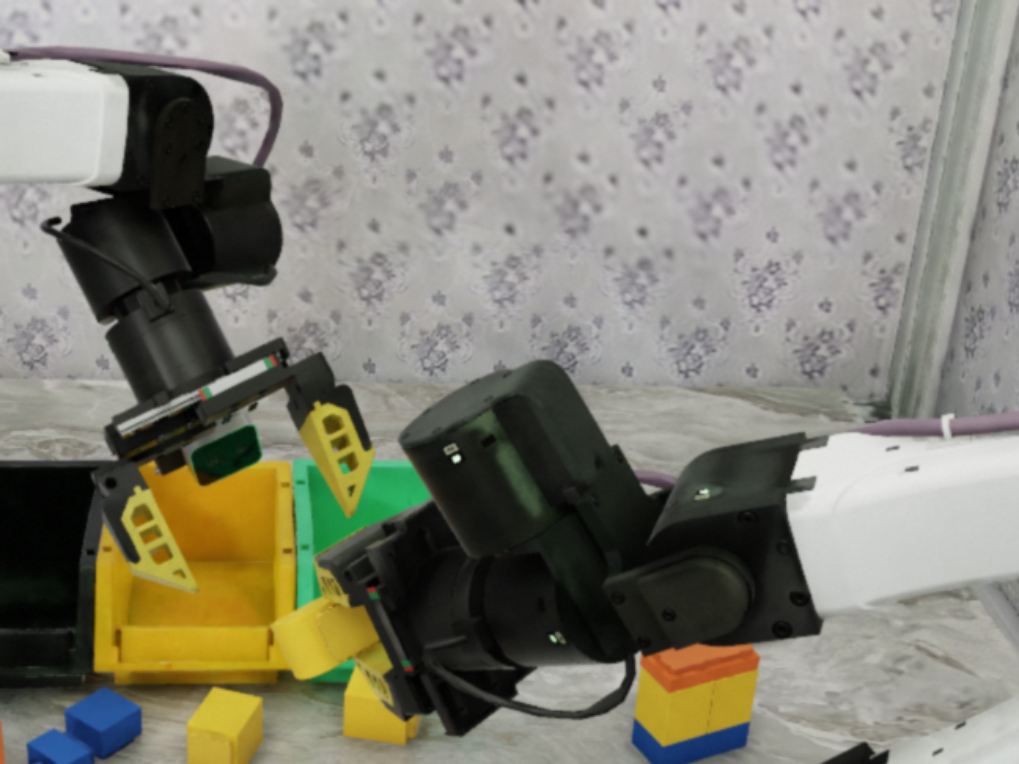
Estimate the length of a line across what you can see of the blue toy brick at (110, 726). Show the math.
Real size ~ 3.9 cm
Opposite edges: (81, 701), (131, 743)
Apparent size = sqrt((131 - 81)**2 + (743 - 701)**2) = 65 px
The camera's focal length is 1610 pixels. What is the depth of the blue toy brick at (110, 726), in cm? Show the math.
Distance from the camera = focal length * real size / apparent size = 1610 * 3.9 / 65 = 96.6 cm
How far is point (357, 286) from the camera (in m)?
1.389
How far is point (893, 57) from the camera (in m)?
1.340
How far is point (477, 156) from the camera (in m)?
1.345
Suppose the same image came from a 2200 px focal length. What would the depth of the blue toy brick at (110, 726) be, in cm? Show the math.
Distance from the camera = focal length * real size / apparent size = 2200 * 3.9 / 65 = 132.0 cm
